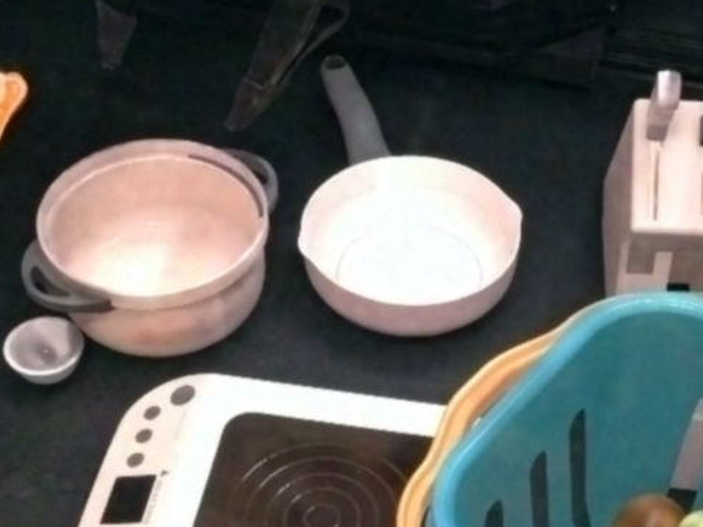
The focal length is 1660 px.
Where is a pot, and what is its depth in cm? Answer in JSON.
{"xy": [171, 287], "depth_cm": 87.8}
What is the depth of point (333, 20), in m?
0.807
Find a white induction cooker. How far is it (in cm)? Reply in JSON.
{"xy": [272, 479], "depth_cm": 76.1}
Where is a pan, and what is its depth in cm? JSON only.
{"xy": [411, 241], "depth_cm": 90.4}
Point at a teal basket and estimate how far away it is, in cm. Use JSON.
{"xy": [622, 351], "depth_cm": 71.4}
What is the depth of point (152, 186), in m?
0.890
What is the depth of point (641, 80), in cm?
99.8
